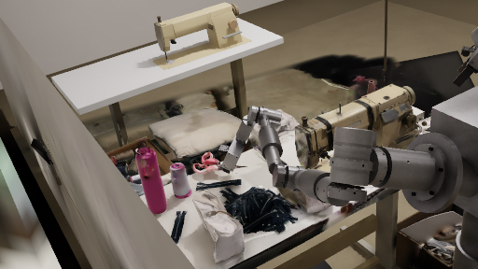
Q: Work out which of the pink snips at (207, 169) and the white cushion is closer to the camera.
A: pink snips
Q: Can the hand, opened 0.032 m, get around the pink bottle at (150, 162)?
A: no
Q: depth from camera for the pink bottle at (150, 162)
I need it in m. No need to be exact. Leave out the unit.
A: 1.7
